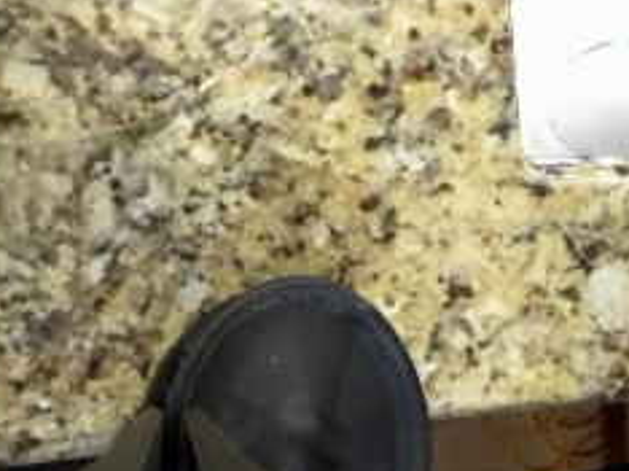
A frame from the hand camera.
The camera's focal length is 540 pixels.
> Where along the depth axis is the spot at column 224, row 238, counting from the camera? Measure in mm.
199 millimeters
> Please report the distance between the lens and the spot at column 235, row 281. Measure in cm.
20.1 centimeters
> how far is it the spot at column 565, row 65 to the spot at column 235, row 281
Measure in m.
0.324 meters
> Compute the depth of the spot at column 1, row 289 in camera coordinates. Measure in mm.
173 millimeters
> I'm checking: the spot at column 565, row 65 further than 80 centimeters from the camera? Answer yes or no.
no
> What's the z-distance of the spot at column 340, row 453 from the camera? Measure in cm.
15.2 centimeters
